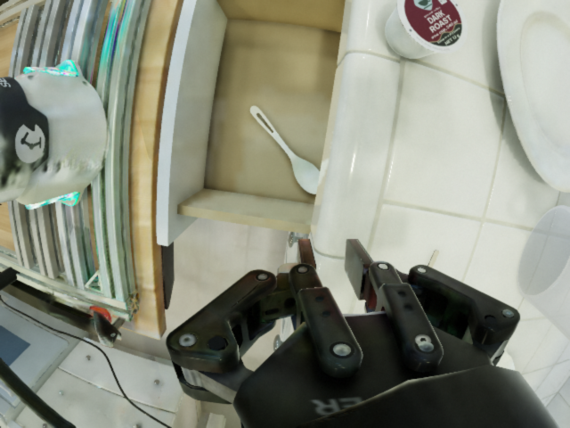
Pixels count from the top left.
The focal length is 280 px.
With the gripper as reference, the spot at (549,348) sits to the right.
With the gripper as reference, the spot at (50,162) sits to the left.
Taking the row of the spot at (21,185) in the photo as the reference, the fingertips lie below it.
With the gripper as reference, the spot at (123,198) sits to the left.
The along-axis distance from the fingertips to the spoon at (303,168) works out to 22.9 centimetres.
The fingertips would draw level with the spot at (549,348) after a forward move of 1.5 centimetres.
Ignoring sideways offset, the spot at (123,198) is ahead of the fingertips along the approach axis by 15.6 centimetres.
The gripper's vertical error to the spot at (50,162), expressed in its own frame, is 6.3 centimetres up.
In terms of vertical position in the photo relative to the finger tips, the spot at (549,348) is further down.
